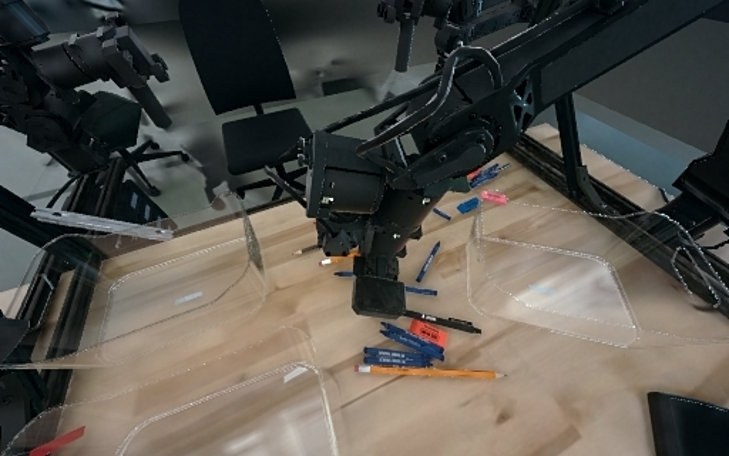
how far between the black pen at (x=457, y=327) and the blue crayon at (x=432, y=354)
(in m)
=> 0.052 m
what depth is the blue crayon at (x=432, y=354) at
(in m)
=> 0.314 m
Give the 3D distance separating the clear bin at (x=160, y=305) and the orange pencil at (x=489, y=375). (in m)
=> 0.468 m
